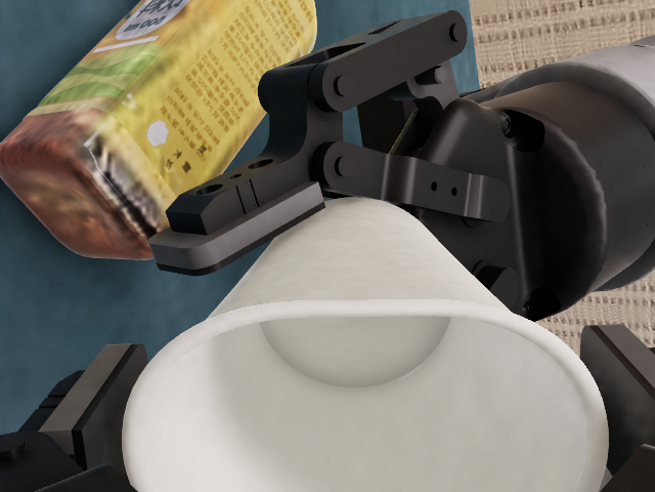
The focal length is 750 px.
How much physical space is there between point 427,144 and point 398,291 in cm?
9.8

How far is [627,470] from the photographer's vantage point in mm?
84

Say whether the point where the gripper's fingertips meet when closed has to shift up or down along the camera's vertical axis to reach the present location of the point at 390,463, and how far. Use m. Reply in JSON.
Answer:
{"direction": "down", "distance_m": 0.023}

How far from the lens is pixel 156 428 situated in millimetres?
128

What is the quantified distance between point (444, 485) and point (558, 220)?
0.352ft

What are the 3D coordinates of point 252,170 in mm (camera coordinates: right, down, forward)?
(-18, -18, 175)

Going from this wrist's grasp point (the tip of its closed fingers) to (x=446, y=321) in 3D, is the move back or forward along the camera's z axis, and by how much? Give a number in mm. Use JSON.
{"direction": "forward", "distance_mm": 41}

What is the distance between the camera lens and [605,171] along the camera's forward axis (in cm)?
22.6

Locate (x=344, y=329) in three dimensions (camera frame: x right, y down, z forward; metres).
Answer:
(0.004, 0.022, 0.197)

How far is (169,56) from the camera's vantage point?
0.279 meters

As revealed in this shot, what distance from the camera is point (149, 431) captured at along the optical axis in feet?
0.413

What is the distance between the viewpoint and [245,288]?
5.40 inches

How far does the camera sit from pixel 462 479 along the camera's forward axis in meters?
0.152

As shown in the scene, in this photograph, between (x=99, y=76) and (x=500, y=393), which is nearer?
(x=500, y=393)

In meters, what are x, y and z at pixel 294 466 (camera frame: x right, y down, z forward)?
(-0.007, 0.047, 0.161)

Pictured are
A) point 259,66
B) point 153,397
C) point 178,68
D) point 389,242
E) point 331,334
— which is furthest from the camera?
point 259,66

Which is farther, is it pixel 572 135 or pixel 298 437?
pixel 572 135

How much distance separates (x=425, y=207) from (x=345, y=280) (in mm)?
73

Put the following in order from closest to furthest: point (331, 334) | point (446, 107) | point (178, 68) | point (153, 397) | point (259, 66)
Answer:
point (153, 397)
point (331, 334)
point (446, 107)
point (178, 68)
point (259, 66)

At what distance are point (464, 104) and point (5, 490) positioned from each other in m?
0.164

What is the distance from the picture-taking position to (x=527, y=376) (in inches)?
5.75

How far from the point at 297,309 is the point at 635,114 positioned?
0.183 m

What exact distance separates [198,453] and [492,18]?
101.3 centimetres

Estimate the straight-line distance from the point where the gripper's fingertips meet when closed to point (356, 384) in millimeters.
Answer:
48

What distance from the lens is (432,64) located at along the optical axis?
20.1 cm

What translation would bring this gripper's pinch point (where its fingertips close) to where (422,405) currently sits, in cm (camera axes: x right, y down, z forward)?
(1.6, 1.4, 2.8)

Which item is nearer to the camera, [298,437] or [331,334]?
[298,437]
